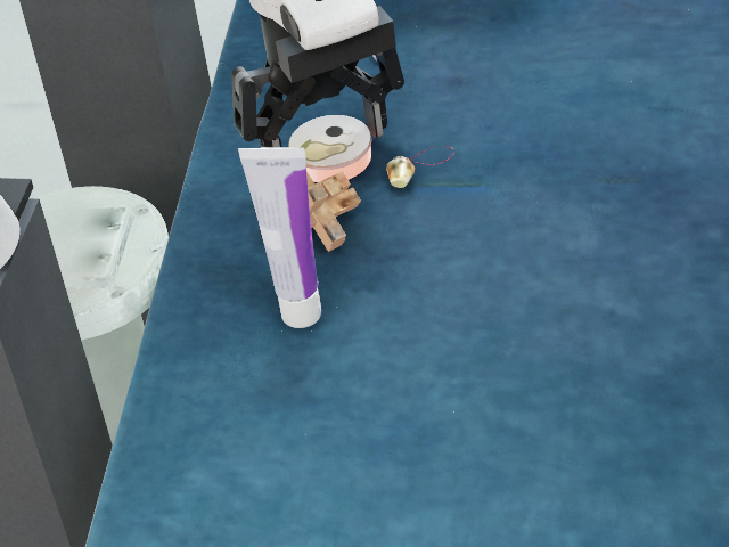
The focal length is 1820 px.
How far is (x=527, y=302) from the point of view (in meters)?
1.428

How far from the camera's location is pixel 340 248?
1499mm

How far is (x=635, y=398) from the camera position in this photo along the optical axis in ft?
4.395

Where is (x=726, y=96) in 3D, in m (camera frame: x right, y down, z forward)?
(0.316, -0.155, 1.594)

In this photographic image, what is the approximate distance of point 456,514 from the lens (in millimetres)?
1276

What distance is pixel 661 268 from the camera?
144.0cm

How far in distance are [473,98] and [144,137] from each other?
1.659 feet

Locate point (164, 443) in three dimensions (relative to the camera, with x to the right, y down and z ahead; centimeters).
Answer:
(-14.9, 12.7, 135.7)

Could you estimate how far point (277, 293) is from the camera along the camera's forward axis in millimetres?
1415

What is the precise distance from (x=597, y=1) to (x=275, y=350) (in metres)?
0.526

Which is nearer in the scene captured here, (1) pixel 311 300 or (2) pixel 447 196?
(1) pixel 311 300

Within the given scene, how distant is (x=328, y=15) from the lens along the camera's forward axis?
1.399m

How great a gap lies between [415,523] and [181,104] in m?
0.851

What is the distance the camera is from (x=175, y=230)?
5.052ft

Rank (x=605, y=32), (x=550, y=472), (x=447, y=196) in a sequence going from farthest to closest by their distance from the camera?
1. (x=605, y=32)
2. (x=447, y=196)
3. (x=550, y=472)

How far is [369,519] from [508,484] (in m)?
0.101

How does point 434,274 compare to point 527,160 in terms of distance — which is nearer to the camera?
point 434,274
